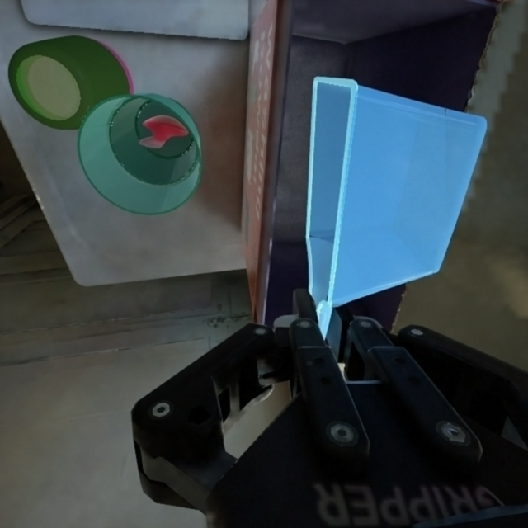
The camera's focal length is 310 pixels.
gripper lateral delta to the green cup at <69, 68> (inches; use signs: + is right) ... -6.5
sideways alignment to the red spoon (inches; count right as positive) ... -4.2
the green cup at <69, 68> height off gripper centerline, wrist view (inches; count up as positive) ... +5.5
the red spoon offset above or below gripper aim (wrist camera) (inches; use signs: + is up) ... +4.1
remaining TCP advance to the red spoon (inches) ... 4.6
